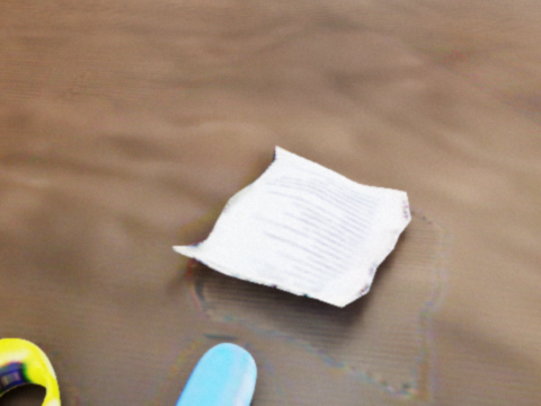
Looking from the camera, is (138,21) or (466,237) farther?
(138,21)

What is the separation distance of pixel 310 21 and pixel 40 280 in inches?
5.48

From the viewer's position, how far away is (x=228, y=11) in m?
0.242

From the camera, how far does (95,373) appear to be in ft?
0.444

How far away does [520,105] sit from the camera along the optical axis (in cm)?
20.0

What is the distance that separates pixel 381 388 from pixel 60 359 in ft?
0.227

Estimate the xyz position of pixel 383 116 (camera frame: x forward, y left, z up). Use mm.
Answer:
(196, -35, 27)

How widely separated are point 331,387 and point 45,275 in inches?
2.90

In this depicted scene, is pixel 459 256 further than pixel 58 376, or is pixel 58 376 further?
pixel 459 256

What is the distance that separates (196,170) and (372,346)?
72mm

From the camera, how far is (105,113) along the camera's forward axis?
199 millimetres

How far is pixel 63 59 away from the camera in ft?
0.722

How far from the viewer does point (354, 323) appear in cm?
14.3

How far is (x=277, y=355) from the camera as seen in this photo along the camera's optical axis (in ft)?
0.451

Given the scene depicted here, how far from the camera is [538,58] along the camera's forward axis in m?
0.219

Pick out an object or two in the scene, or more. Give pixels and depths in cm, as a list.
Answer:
- yellow handled scissors (0, 356): 13.1 cm
- white packet (316, 205): 16.0 cm

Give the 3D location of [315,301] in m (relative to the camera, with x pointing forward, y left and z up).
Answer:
(0.147, -0.010, -0.023)

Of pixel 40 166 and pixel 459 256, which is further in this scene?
pixel 40 166
